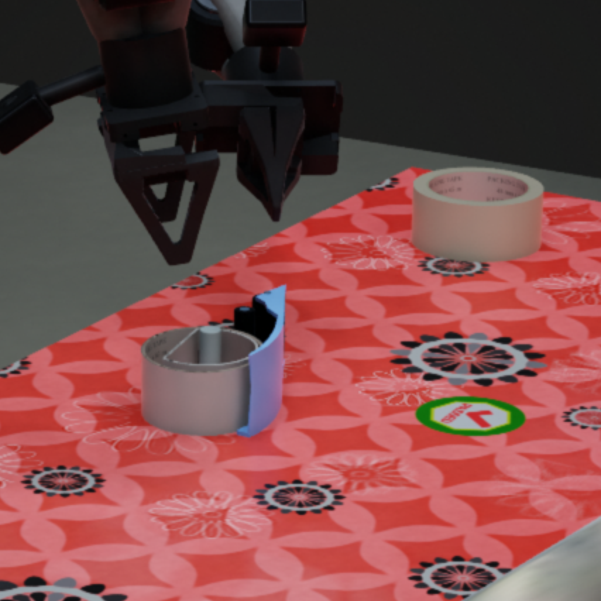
In camera coordinates, the beige tape roll seen at x=502, y=226 has a depth of 9ft.
The picture puts the blue tape dispenser seen at x=265, y=374 at a depth of 8ft.
The spot at pixel x=280, y=61 lies at roughly 8ft from the camera.
The spot at pixel x=240, y=333 sits 8ft from the camera.
